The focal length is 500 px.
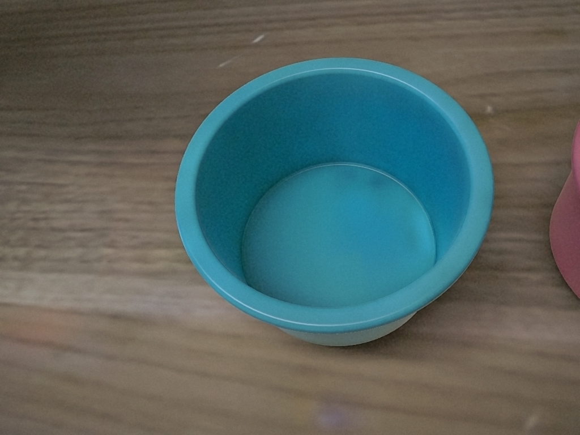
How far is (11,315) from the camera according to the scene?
0.525 ft

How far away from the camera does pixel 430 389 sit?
13.3cm

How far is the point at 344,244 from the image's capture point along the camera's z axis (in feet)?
0.494

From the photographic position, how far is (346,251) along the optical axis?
0.490 feet

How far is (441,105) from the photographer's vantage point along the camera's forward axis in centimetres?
12.1

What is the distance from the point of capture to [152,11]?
0.220m

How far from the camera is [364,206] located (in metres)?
0.155

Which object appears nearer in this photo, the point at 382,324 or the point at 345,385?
the point at 382,324

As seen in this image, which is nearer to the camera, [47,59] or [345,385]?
[345,385]

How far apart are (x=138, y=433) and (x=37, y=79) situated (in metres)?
0.152

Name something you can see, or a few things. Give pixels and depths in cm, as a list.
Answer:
- teal cup (318,215): 15.6 cm

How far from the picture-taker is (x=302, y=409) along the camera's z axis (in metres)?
0.135

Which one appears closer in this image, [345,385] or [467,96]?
[345,385]

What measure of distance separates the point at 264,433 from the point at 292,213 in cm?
6.4

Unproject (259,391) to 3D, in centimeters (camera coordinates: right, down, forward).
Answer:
(-0.8, 4.9, 13.9)

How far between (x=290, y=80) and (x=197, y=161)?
0.110ft

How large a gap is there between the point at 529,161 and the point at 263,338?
10.2 centimetres

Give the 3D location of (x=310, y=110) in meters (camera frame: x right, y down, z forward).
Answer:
(0.006, -0.031, 0.143)
